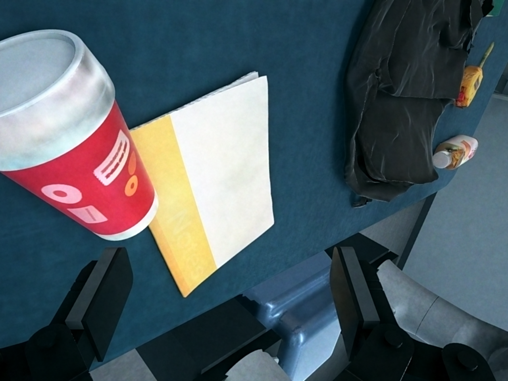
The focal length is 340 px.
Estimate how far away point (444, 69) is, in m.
0.570
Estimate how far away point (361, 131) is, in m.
0.492
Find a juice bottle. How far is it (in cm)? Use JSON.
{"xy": [460, 150], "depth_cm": 80.1}
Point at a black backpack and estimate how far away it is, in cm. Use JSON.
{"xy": [417, 62], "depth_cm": 50.0}
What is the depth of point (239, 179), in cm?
36.3
